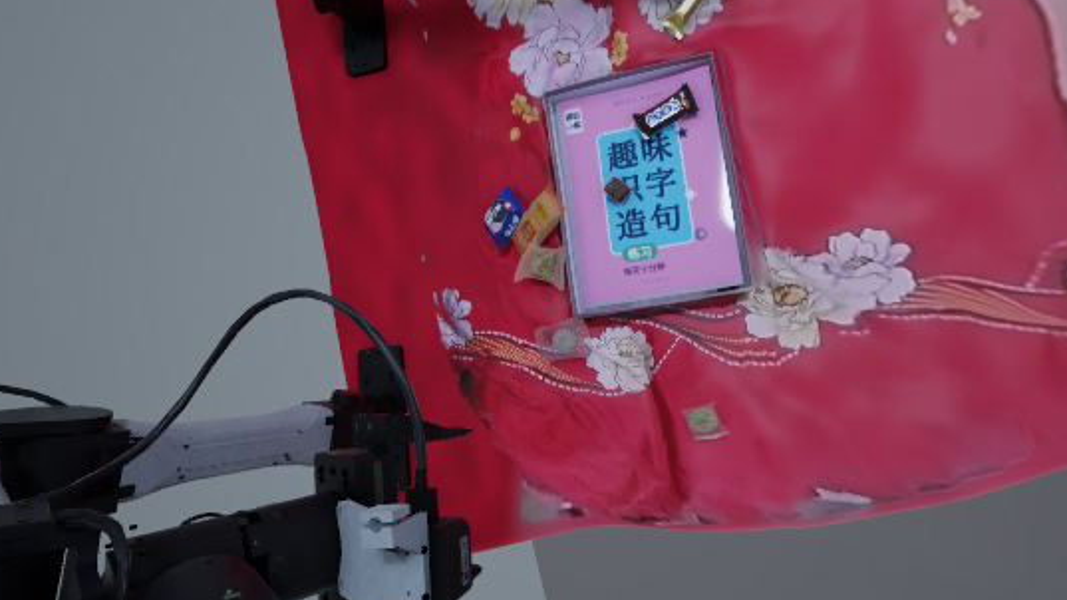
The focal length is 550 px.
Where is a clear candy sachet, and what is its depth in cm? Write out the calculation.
Location: (569, 342)
Opposite edges: (538, 349), (590, 333)
Size in the image = sqrt((590 - 538)**2 + (349 - 333)**2) = 54 px
Actual size ~ 7.3 cm
Depth = focal length * actual size / size in the image = 550 * 7.3 / 54 = 74.4 cm
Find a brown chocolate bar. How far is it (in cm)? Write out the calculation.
Location: (670, 104)
Opposite edges: (637, 127), (693, 96)
Size in the image = sqrt((693 - 637)**2 + (127 - 96)**2) = 64 px
Actual size ~ 8.1 cm
Depth = focal length * actual size / size in the image = 550 * 8.1 / 64 = 69.6 cm
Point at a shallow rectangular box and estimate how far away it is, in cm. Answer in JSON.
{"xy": [666, 70], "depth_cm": 72.8}
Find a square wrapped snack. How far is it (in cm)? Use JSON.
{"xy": [539, 265], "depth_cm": 71.8}
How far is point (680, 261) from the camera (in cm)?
70.5
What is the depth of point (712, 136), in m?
0.712
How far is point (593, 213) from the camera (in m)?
0.741
